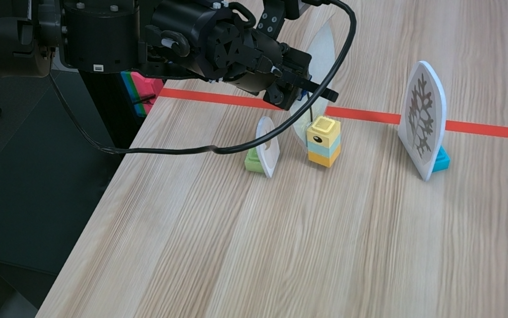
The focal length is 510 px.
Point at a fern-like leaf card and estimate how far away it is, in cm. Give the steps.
Position in the image: (430, 125)
Endpoints: (418, 61), (426, 181)
Apparent size = √((426 − 418)² + (181 − 61)²) = 120 px
Actual size ≈ 15.5 cm
Depth = focal length × actual size / apparent size = 510 × 15.5 / 120 = 65.9 cm
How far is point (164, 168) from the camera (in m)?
0.73
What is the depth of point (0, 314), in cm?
145.2
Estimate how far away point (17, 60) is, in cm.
37.9
